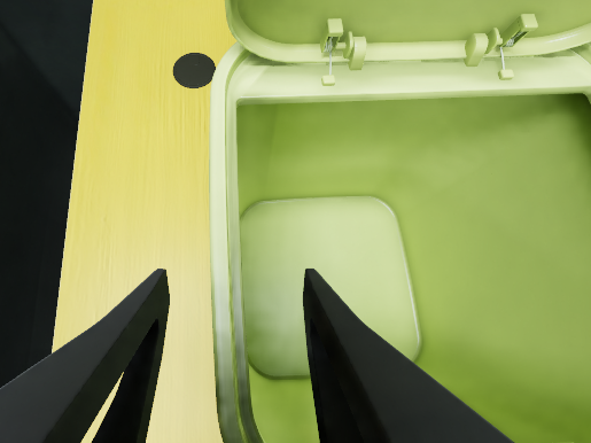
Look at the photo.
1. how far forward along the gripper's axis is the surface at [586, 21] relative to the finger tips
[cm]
10.9
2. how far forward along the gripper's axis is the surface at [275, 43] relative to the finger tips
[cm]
10.7
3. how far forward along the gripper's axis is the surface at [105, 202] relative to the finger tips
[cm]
29.2
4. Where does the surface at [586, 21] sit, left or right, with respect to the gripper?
right
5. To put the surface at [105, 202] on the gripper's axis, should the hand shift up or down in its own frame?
down
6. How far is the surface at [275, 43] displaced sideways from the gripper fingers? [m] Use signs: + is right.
0.017
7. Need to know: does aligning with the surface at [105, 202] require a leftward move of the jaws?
yep
